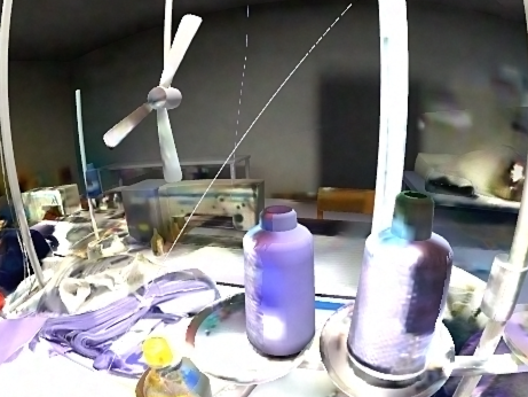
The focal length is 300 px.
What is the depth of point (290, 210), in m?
0.214
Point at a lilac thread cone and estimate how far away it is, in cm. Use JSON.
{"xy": [267, 295], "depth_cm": 21.3}
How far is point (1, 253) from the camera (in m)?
0.852
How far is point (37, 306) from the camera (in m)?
0.702
